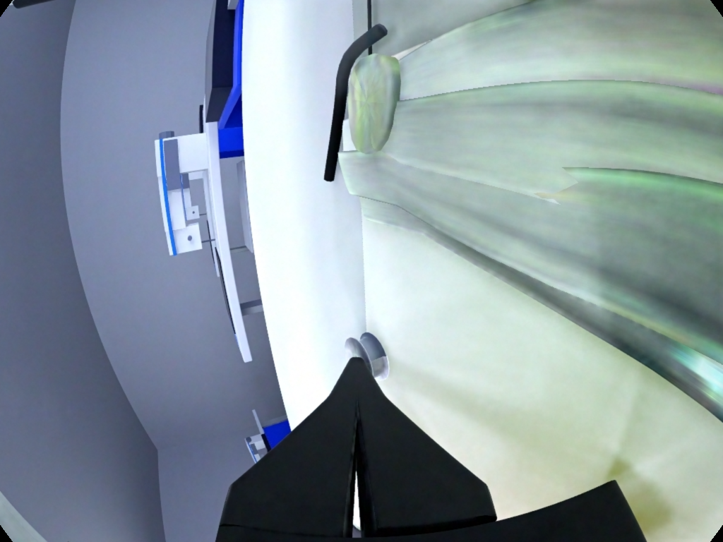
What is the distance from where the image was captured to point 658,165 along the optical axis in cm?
1.9

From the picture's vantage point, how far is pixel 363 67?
0.207 ft

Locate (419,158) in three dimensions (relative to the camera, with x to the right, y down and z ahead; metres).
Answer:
(0.011, -0.022, 0.057)

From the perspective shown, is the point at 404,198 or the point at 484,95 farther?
the point at 404,198

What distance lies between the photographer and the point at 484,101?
3.8 centimetres

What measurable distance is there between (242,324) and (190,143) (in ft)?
2.605

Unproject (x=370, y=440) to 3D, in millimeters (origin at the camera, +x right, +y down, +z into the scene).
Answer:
(2, 34, 55)

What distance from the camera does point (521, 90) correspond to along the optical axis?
3.2 centimetres

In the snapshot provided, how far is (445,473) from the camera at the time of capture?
0.043 meters

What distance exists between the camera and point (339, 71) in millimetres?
86

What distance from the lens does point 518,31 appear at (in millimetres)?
29

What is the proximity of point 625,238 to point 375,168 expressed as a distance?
2.40 inches

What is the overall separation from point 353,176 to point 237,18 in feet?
2.317

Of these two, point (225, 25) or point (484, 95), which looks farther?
point (225, 25)

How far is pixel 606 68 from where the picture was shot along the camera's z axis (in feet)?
0.069

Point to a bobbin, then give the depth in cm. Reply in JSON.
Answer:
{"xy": [365, 346], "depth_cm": 11.0}

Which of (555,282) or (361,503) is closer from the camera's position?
(555,282)

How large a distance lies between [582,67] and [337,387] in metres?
0.087
